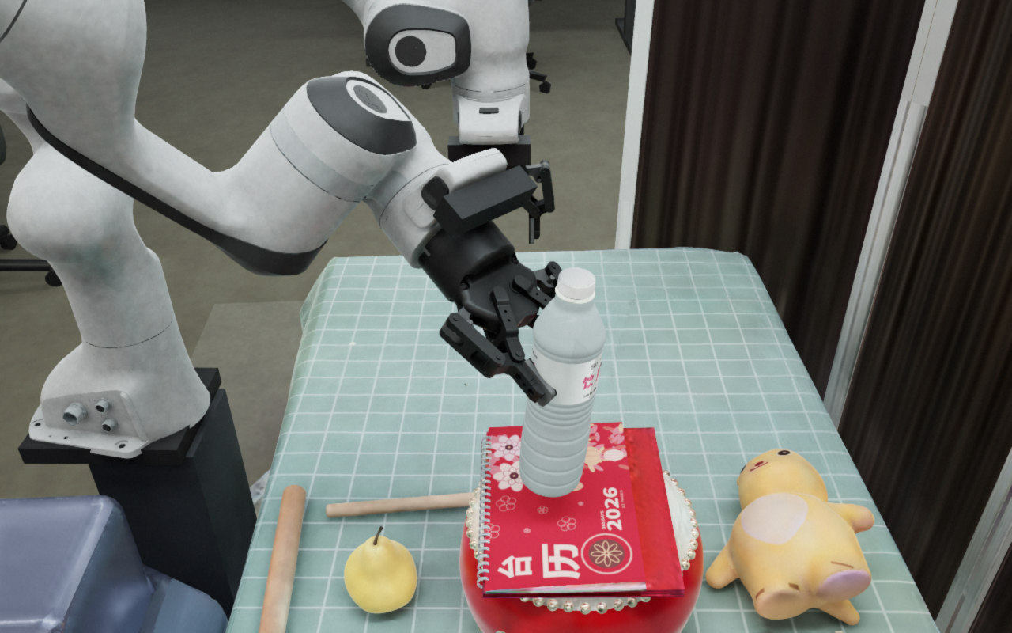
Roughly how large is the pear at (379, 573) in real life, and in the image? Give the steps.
Actual size ≈ 7.7 cm
Endpoints: (355, 549), (407, 602)
Apparent size = √((407 - 355)² + (602 - 549)²) = 74 px
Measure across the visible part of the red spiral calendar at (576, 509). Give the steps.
Actual size ≈ 18.1 cm
Endpoints: (479, 510), (669, 509)
Apparent size = √((669 - 479)² + (510 - 509)²) = 190 px
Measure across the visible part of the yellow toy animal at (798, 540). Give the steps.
Actual size ≈ 13.2 cm
Endpoints: (736, 520), (866, 563)
Apparent size = √((866 - 736)² + (563 - 520)²) = 137 px
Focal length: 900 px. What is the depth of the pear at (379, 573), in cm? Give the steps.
Depth = focal length · actual size / apparent size = 900 · 7.7 / 74 = 93.6 cm
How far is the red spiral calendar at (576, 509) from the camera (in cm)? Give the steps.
Depth = focal length · actual size / apparent size = 900 · 18.1 / 190 = 85.7 cm
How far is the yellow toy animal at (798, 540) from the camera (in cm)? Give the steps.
Depth = focal length · actual size / apparent size = 900 · 13.2 / 137 = 86.7 cm
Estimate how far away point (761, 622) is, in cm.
91.8
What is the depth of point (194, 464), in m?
1.15
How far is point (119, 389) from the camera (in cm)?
108.9
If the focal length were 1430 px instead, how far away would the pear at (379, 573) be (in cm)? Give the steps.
Depth = focal length · actual size / apparent size = 1430 · 7.7 / 74 = 148.8 cm
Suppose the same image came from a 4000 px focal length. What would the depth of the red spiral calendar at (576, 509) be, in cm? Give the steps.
Depth = focal length · actual size / apparent size = 4000 · 18.1 / 190 = 381.1 cm
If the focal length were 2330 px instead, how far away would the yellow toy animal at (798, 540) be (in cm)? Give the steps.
Depth = focal length · actual size / apparent size = 2330 · 13.2 / 137 = 224.5 cm
